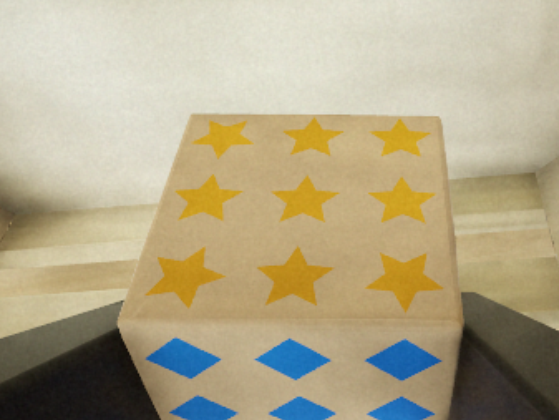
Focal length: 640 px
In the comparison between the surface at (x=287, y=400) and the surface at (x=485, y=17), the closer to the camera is the surface at (x=287, y=400).
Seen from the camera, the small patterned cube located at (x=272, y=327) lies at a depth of 5 cm.
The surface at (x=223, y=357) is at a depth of 6 cm.
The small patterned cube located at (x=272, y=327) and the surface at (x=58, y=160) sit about 10 cm from each other.
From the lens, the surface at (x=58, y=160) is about 14 cm away.
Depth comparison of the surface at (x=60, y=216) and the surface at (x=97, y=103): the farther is the surface at (x=60, y=216).
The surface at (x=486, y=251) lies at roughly 15 cm from the camera.
